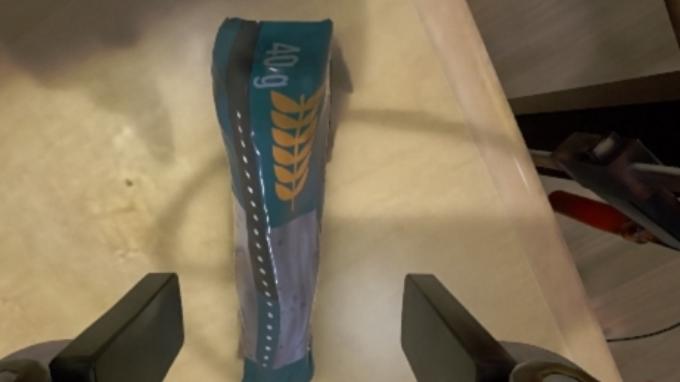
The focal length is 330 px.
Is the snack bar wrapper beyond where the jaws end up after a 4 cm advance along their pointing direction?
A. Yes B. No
B
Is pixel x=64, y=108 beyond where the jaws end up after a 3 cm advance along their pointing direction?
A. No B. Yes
B
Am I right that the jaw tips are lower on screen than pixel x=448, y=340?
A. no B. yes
A
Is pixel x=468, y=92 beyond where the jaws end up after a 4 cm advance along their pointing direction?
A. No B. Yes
B
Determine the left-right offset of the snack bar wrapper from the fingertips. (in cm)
Left: 0.4 cm.
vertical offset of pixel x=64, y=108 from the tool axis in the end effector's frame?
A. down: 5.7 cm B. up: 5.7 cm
B
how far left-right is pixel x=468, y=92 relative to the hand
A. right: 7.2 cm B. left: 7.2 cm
A
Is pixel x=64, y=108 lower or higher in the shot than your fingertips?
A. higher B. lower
A
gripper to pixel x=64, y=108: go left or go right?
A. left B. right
A
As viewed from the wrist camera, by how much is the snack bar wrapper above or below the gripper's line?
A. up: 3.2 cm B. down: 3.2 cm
A
